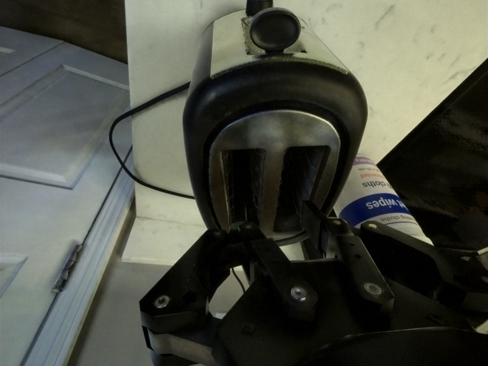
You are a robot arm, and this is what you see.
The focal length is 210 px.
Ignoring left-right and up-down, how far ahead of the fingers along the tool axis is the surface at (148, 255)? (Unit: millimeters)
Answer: 273
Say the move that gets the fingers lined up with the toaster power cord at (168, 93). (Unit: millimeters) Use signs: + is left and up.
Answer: 132, 111
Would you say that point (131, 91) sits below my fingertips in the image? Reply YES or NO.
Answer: NO
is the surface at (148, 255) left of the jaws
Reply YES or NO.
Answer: YES
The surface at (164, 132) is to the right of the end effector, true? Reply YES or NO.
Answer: NO
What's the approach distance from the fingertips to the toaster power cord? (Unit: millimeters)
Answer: 180
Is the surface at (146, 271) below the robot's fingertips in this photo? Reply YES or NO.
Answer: YES
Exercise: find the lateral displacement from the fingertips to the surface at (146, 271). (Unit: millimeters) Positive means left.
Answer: 245
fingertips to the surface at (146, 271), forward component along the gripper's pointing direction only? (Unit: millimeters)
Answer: 261
